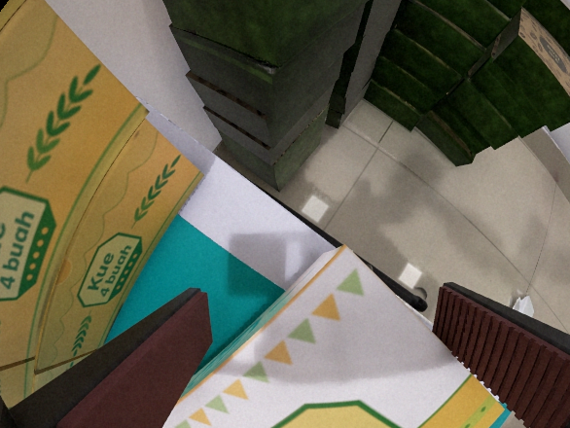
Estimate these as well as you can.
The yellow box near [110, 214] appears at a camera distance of 94 mm.
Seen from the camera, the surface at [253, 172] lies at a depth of 497 mm.
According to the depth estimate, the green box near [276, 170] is 383 mm from the camera.
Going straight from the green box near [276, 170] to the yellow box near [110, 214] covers 305 mm.
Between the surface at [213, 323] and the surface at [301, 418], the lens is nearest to the surface at [301, 418].
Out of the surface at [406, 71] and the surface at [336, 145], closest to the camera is the surface at [406, 71].
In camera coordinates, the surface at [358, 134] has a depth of 509 mm.
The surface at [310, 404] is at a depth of 66 mm.
